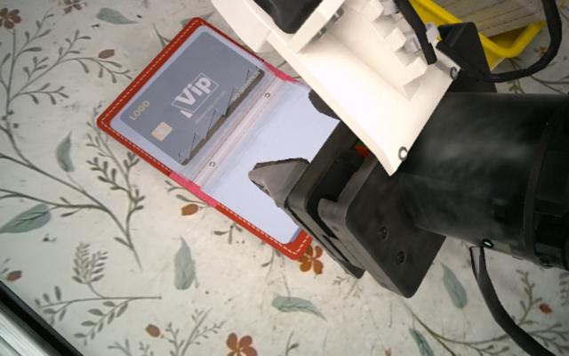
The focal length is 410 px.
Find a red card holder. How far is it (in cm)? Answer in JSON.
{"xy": [276, 130], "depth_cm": 25.9}
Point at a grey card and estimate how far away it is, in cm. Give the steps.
Location: (245, 93)
Opposite edges: (181, 164), (263, 71)
Size in the image = sqrt((263 - 181)^2 + (164 - 71)^2) = 124 px
Physical size ≈ 8.4 cm
Distance from the camera = focal length * physical size / size in the image = 410 * 8.4 / 124 = 27.8 cm
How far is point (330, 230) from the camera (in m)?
0.16
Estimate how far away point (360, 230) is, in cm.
14.4
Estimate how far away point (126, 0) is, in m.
0.31
